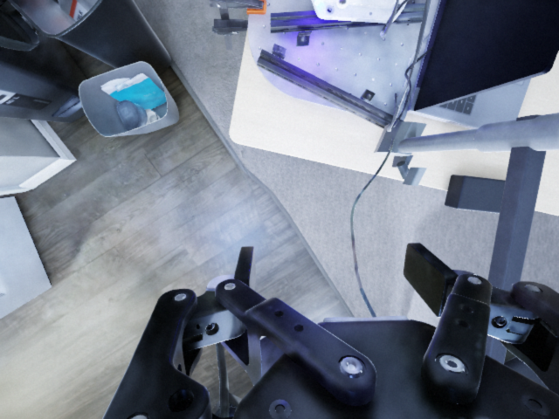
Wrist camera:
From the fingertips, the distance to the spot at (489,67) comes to 426 millimetres.
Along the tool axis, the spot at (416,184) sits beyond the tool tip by 366 millimetres.
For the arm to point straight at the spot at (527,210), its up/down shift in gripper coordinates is 11 millimetres down.
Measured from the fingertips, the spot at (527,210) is 251 millimetres away.
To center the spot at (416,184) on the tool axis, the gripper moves 245 millimetres to the right and 41 millimetres down.
